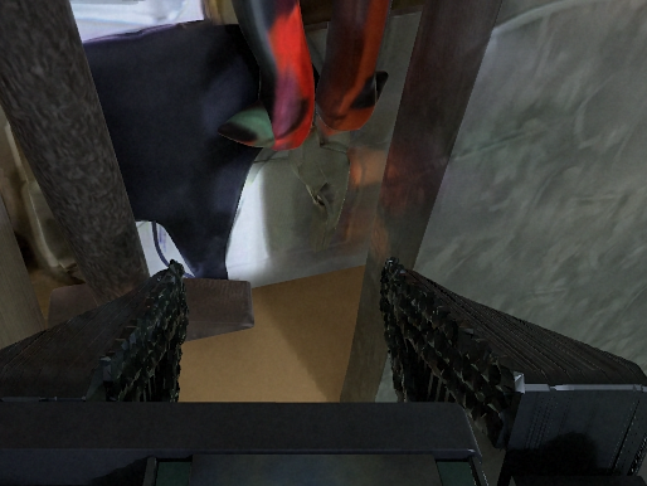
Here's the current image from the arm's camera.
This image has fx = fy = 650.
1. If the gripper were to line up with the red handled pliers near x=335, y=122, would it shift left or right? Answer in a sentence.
Compared with the jaws, the red handled pliers near x=335, y=122 is off to the right.
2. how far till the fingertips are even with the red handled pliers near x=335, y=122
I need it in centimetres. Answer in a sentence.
The along-axis distance from the fingertips to the red handled pliers near x=335, y=122 works out to 12.0 centimetres.
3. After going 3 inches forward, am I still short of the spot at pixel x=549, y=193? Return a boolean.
False
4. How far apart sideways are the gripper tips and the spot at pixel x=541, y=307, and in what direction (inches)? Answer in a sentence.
The lateral offset of the spot at pixel x=541, y=307 from the gripper fingertips is 4.0 inches to the right.
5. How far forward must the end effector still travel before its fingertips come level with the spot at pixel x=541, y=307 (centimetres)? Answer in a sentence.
The fingertips would come level with the spot at pixel x=541, y=307 after a forward move of 6.5 centimetres.
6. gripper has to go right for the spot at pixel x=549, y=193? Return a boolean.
True
